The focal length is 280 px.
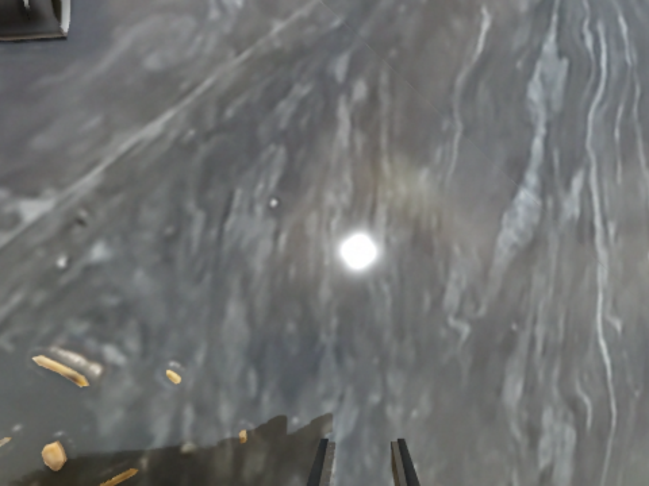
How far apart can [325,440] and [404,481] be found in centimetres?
4.3

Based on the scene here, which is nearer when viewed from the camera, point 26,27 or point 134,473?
point 134,473

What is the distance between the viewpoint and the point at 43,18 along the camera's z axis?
21.9 cm

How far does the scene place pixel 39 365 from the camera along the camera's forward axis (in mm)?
196

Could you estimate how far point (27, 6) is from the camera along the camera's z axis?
21.4 cm

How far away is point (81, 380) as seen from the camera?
0.195 m

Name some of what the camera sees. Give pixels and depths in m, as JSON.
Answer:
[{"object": "wood chip", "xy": [83, 382], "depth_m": 0.195}]

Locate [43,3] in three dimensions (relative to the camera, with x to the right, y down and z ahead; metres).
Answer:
(-0.175, -0.157, 0.214)

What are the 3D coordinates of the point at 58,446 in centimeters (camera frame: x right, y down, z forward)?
(-14.7, 11.8, 19.0)

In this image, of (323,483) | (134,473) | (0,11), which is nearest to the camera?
(323,483)

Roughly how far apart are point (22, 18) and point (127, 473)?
11.71 inches

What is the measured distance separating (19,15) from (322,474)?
0.325 m

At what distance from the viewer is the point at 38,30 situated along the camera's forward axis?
224 millimetres

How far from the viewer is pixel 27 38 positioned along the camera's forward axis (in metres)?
0.229

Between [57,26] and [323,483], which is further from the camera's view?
[57,26]

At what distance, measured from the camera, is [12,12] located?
0.215 meters

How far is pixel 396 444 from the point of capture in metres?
0.128
